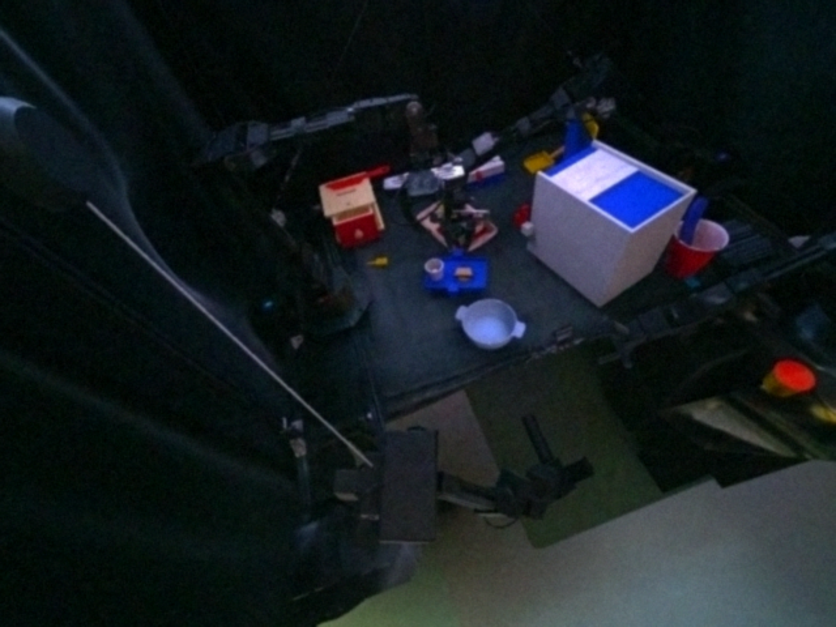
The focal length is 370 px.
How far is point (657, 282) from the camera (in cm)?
87.0
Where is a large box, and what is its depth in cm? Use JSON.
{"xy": [630, 235], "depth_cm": 65.4}
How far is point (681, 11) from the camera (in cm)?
92.3
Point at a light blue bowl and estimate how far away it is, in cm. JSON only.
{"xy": [497, 331], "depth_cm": 86.0}
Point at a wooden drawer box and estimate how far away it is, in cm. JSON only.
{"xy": [344, 196], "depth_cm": 106.0}
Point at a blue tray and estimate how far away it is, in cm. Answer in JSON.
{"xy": [444, 284], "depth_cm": 92.2}
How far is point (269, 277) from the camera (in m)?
1.032
